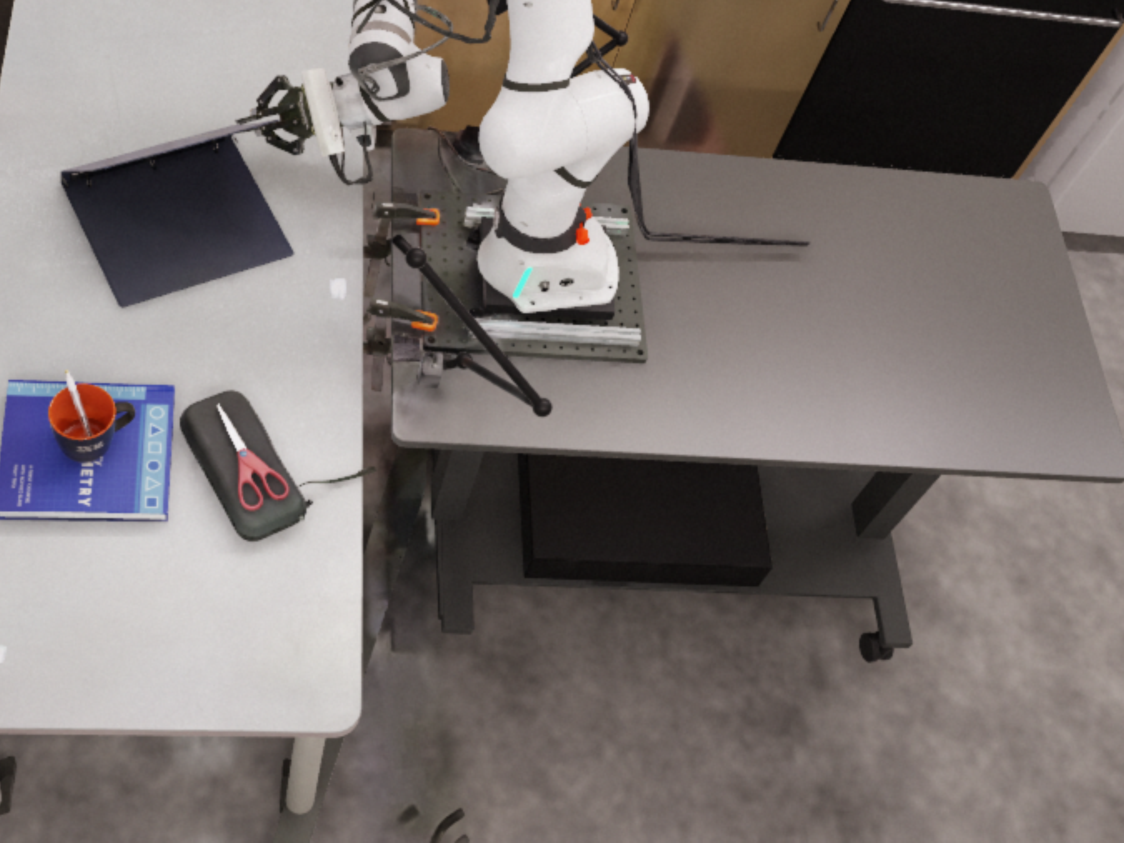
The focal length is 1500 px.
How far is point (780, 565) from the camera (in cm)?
303.6
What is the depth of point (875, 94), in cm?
344.0
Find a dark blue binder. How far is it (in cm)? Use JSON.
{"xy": [170, 202], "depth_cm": 243.0}
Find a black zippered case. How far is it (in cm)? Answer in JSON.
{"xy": [218, 450], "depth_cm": 214.8}
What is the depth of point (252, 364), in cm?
230.0
